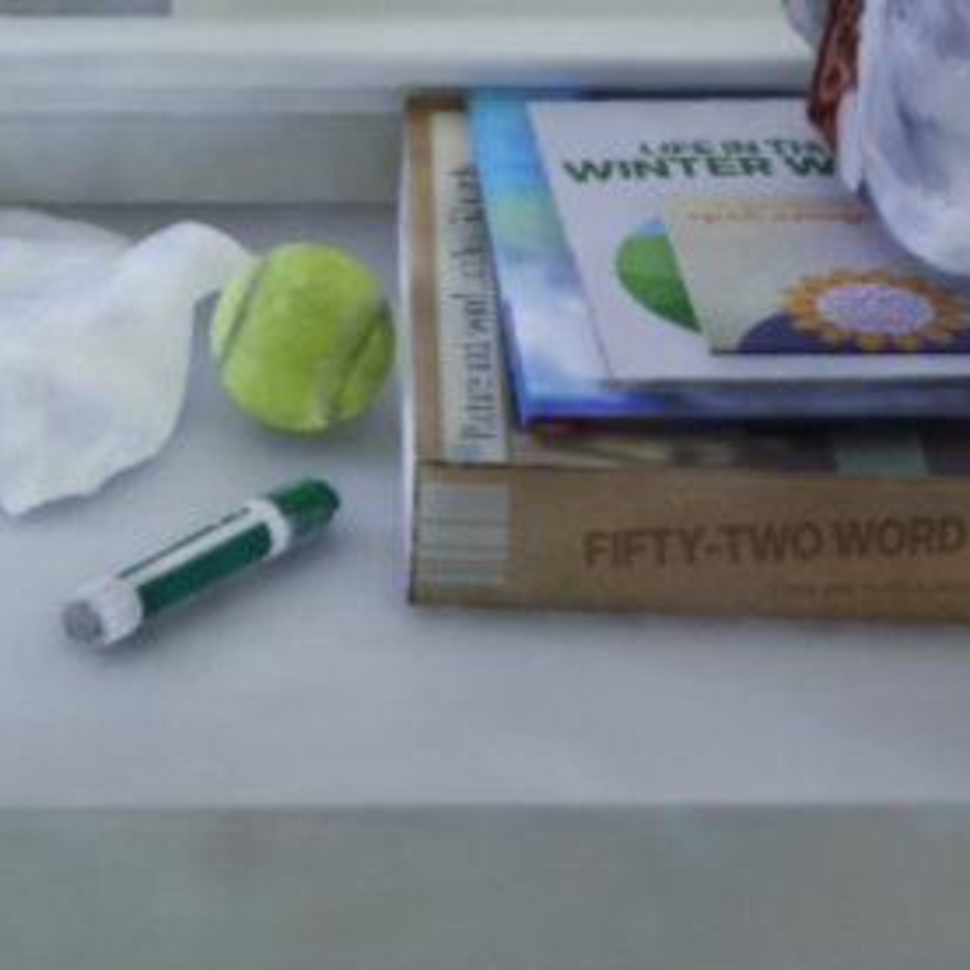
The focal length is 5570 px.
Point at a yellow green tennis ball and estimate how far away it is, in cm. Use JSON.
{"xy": [334, 355], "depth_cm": 185.0}
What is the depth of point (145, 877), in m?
1.678
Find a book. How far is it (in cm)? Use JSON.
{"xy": [600, 211], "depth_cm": 189.2}
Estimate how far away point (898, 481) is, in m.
1.743
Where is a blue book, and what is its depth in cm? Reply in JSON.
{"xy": [548, 390], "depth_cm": 178.2}
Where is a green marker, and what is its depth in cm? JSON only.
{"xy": [173, 583], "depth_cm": 176.1}
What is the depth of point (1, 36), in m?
1.999
